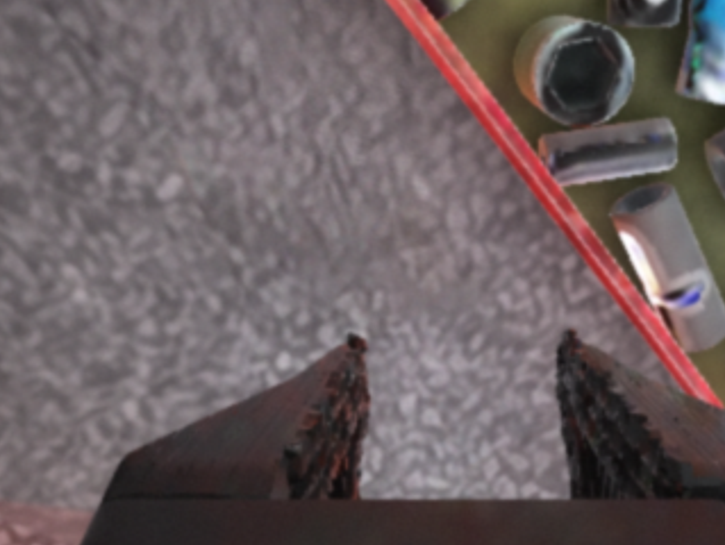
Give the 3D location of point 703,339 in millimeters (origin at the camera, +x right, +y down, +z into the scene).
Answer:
(98, 19, 252)

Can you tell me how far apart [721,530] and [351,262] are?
0.599ft

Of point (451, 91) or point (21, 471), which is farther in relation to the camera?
point (21, 471)

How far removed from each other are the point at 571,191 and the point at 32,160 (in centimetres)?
15.0

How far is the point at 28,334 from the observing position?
0.271 m

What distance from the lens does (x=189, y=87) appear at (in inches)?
9.82

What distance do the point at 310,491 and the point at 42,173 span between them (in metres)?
0.172

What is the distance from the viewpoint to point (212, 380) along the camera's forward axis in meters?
0.278

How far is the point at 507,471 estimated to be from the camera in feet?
0.954

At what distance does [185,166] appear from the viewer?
0.841ft

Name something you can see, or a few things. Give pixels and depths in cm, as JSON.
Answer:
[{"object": "steel socket", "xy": [617, 148], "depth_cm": 23.8}]

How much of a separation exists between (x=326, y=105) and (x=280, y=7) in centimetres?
2.8

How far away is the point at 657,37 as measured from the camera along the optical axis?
242 mm

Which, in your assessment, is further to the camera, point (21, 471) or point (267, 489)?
point (21, 471)

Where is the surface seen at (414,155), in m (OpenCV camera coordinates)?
(0.015, -0.033, 0.256)

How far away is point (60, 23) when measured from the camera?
0.244 meters

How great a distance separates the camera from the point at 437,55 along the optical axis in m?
0.199

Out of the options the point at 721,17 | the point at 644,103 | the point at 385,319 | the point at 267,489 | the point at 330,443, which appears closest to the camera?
the point at 267,489
